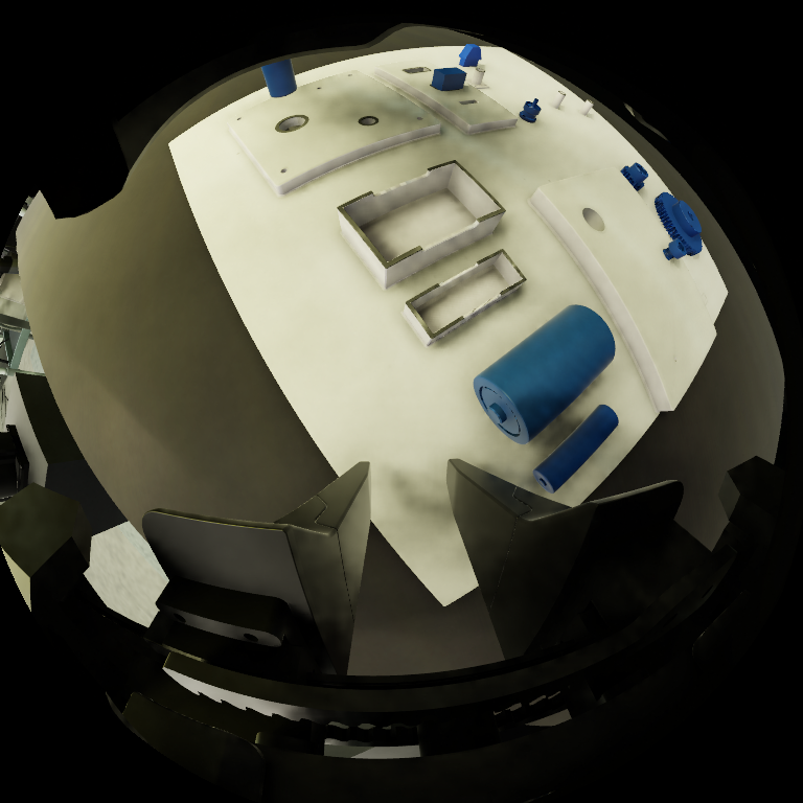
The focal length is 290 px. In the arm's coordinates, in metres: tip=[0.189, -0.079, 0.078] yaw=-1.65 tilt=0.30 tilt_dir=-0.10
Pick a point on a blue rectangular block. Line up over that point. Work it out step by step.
Blue rectangular block: pixel (440, 76)
Going straight down, the gripper lands at: (406, 467)
Offset right in the image ≈ 0.028 m
Offset up in the image ≈ 0.253 m
Image right, in the arm's axes = (cos(yaw), sin(yaw)) = (cos(-1.65), sin(-1.65)) = (-0.079, -0.997)
Image up, in the arm's axes = (-sin(yaw), cos(yaw)) = (0.997, -0.079)
Move = offset right × image right + offset up × image up = 0.028 × (-0.079, -0.997) + 0.253 × (0.997, -0.079) = (0.250, -0.048) m
New position = tip + move = (0.189, -0.079) + (0.250, -0.048) = (0.439, -0.127) m
Distance to move = √(0.250² + (-0.048)²) = 0.255 m
Lined up before the move (within 0.02 m)? 0.255 ≥ 0.02, so no
